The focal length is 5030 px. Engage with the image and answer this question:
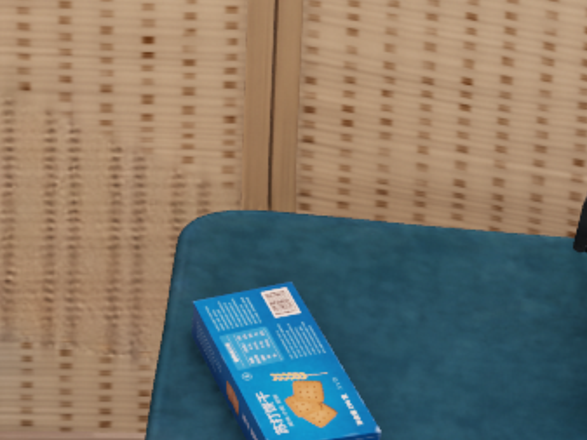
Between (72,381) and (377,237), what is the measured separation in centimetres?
82.5

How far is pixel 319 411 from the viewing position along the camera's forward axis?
4.402 m

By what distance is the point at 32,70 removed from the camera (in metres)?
5.161

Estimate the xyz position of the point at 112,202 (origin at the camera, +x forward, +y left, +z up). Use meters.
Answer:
(5.266, 0.190, 0.018)

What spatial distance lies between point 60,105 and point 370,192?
340 mm

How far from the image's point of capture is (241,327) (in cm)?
449.1

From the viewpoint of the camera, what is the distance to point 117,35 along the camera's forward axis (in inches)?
202.13

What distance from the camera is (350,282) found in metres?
4.615

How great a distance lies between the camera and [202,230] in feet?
15.319

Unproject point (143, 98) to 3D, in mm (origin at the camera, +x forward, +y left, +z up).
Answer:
(5182, 154, 126)

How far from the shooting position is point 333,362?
14.622 feet

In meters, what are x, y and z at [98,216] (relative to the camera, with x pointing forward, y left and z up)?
(5.277, 0.205, 0.004)

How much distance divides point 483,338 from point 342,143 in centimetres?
70.7

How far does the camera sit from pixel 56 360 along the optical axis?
17.708 ft

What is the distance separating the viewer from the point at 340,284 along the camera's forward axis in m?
4.612

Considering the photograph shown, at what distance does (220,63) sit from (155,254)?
260mm
